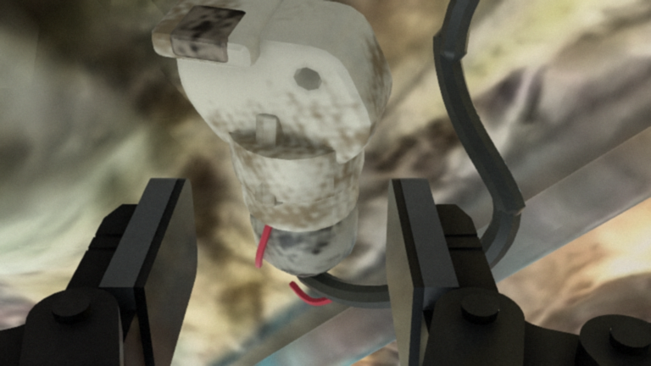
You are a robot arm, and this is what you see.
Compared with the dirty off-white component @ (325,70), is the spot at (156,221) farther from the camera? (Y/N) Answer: N
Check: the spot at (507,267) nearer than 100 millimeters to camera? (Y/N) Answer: N
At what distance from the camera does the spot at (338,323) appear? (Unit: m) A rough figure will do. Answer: 0.23
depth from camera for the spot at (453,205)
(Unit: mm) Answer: 138
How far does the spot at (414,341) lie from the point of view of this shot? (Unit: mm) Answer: 114
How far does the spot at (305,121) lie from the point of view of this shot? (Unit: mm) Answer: 162
